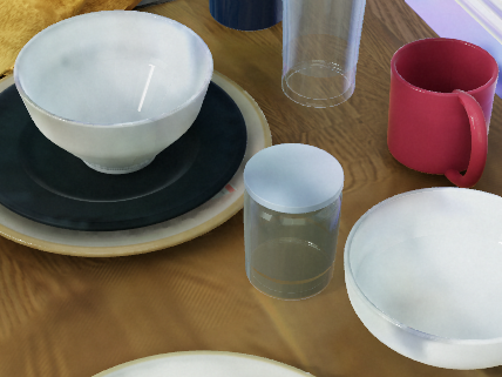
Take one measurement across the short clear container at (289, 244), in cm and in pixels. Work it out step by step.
Physical span ≈ 6.5 cm
Edge pixels: (245, 243), (336, 247)
Apparent span = √((336 - 245)² + (247 - 243)²) = 91 px
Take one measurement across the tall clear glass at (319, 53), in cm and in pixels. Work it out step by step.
Physical span ≈ 6.2 cm
Edge pixels: (282, 53), (357, 54)
Apparent span = √((357 - 282)² + (54 - 53)²) = 75 px
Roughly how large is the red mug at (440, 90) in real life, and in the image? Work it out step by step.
Physical span ≈ 11.1 cm
Edge pixels: (429, 173), (448, 37)
Apparent span = √((448 - 429)² + (173 - 37)²) = 137 px
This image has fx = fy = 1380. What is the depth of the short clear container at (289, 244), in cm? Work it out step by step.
Depth = focal length × physical span / apparent span = 1380 × 6.5 / 91 = 98.6 cm
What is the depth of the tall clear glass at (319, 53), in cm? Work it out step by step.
Depth = focal length × physical span / apparent span = 1380 × 6.2 / 75 = 114.1 cm
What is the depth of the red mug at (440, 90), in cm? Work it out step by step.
Depth = focal length × physical span / apparent span = 1380 × 11.1 / 137 = 111.8 cm
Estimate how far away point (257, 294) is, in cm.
100.2
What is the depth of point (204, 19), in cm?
127.0
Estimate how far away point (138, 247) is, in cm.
100.6
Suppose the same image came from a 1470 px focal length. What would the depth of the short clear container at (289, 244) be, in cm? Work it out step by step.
Depth = focal length × physical span / apparent span = 1470 × 6.5 / 91 = 105.0 cm
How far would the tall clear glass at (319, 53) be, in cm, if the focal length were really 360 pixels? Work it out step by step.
Depth = focal length × physical span / apparent span = 360 × 6.2 / 75 = 29.8 cm
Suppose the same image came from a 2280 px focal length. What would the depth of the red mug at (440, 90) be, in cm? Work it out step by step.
Depth = focal length × physical span / apparent span = 2280 × 11.1 / 137 = 184.7 cm
